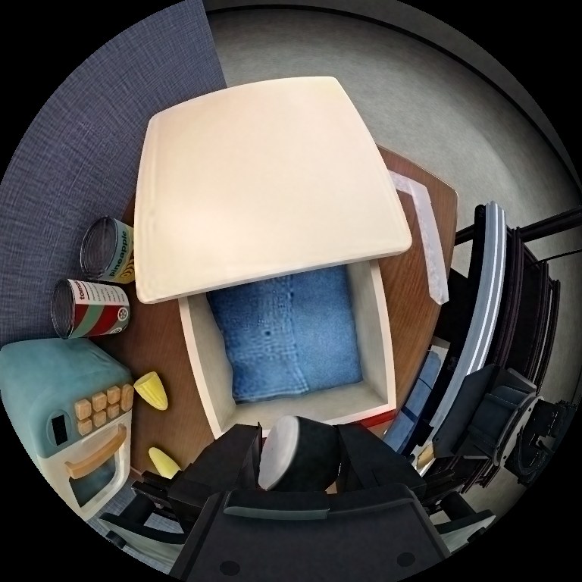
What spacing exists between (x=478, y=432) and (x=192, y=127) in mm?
410

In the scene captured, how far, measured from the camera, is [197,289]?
94mm

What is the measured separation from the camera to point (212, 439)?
0.607ft

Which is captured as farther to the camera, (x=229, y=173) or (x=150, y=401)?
(x=150, y=401)

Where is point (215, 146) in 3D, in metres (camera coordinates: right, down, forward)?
(-0.044, -0.083, 0.098)

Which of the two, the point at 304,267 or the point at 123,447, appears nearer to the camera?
the point at 304,267

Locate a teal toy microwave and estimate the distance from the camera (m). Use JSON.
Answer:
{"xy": [84, 382], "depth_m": 0.109}

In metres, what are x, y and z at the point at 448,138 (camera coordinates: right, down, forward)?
(1.088, -1.057, 0.916)

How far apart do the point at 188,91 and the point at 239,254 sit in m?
0.312

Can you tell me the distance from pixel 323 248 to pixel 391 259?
0.134 m

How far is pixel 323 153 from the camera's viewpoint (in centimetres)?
9.7

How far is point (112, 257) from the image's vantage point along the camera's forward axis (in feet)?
0.471

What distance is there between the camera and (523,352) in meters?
0.226

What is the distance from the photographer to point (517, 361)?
226 mm

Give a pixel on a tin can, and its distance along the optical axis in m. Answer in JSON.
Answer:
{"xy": [116, 255], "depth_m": 0.148}

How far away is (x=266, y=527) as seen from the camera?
0.041 ft

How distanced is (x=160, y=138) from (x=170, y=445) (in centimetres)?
31.1

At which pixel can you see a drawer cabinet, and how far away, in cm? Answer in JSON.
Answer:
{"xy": [205, 189], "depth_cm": 9.7}

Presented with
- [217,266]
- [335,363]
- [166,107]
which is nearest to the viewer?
[217,266]

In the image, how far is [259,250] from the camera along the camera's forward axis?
0.309 ft
